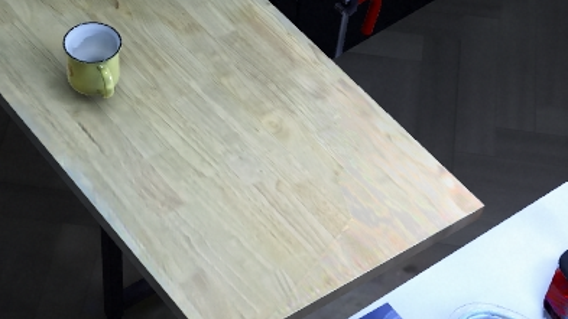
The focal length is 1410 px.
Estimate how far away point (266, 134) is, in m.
2.297
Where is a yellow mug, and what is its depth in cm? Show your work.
Pixel: (97, 78)
Opposite edges: (89, 95), (93, 21)
Size in the image = √((93 - 89)² + (95 - 21)²) = 74 px
Actual size ≈ 12.2 cm
Distance from the camera = focal length × actual size / size in the image = 1410 × 12.2 / 74 = 232.5 cm
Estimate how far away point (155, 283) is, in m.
2.108
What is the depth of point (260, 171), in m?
2.246
